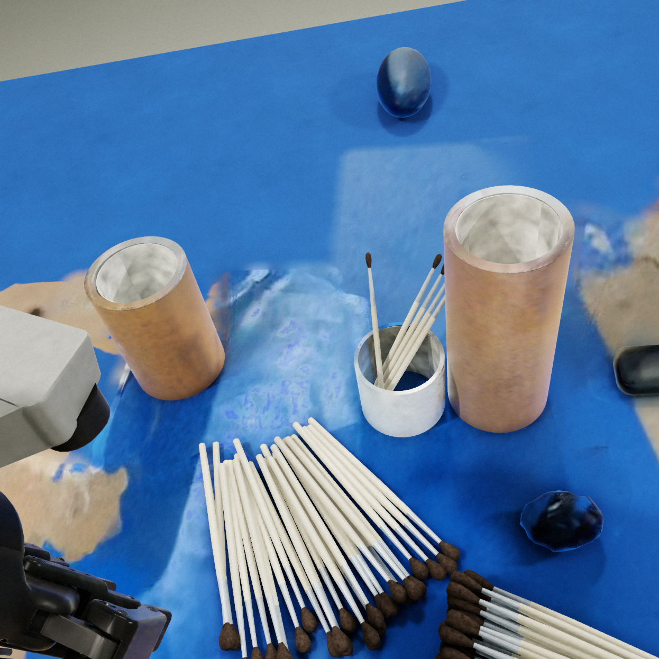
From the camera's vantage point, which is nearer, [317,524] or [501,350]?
[501,350]

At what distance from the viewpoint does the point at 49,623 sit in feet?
0.901

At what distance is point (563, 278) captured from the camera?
0.525 m

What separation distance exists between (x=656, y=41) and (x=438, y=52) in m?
0.318

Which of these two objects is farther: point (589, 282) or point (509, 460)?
point (589, 282)

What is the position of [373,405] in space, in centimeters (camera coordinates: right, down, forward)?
(4.0, 7.0, 64.4)

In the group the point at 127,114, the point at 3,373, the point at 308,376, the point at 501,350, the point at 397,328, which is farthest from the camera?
the point at 127,114

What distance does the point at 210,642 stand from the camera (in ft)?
1.874

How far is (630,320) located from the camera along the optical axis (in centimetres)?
71.8

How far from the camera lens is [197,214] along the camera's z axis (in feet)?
3.037

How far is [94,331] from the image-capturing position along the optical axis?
814mm

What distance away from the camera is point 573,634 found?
0.507 metres

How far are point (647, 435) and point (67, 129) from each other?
0.944m

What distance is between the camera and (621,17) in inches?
42.70

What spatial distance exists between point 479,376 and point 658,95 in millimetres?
589

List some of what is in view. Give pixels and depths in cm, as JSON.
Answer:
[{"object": "single brush", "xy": [376, 340], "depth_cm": 65.7}, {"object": "white cup", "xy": [412, 408], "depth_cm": 63.2}]

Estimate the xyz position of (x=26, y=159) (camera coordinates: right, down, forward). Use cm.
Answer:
(-46.3, -25.9, 106.6)

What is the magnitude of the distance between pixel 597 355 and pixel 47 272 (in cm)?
66.6
